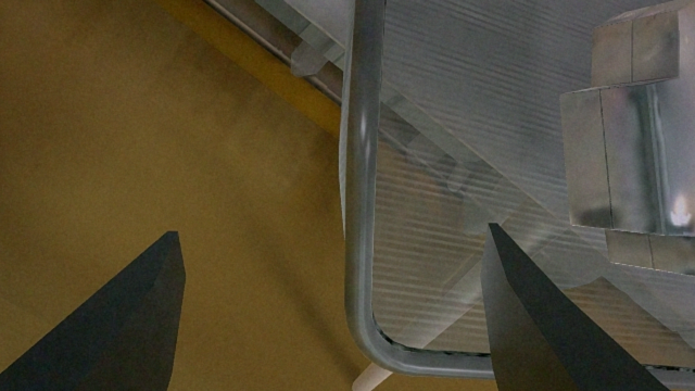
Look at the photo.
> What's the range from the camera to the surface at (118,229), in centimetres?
85.7
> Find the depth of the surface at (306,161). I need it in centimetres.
99.8
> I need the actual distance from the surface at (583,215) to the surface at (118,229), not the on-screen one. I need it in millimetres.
767
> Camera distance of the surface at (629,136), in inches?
6.4
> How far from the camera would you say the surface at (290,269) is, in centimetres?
95.6
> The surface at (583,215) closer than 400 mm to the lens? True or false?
True
